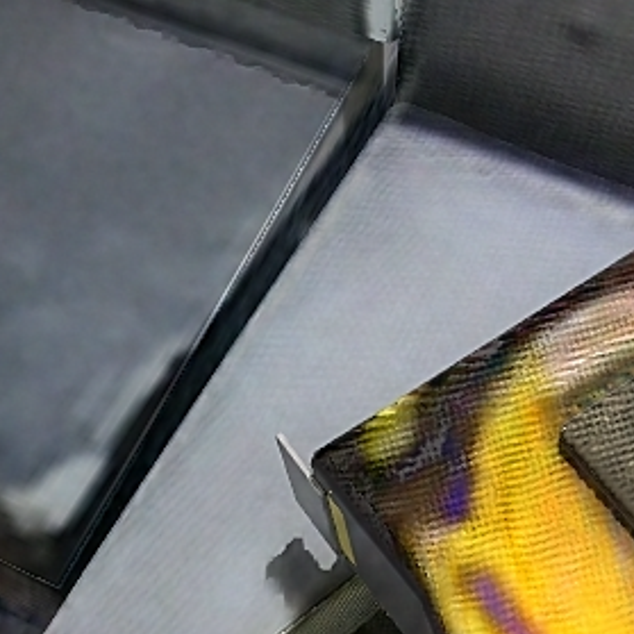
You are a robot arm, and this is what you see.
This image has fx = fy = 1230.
Is pixel (201, 32) in excess of 57 centimetres from the lens? Yes or no?
No.
Is pixel (614, 92) in excess of 10 centimetres from the lens? Yes or no?
Yes.
Is pixel (130, 182) in excess of 10 centimetres from the lens? Yes or no?
Yes.
Is pixel (155, 89) in excess of 40 centimetres from the lens? Yes or no?
No.
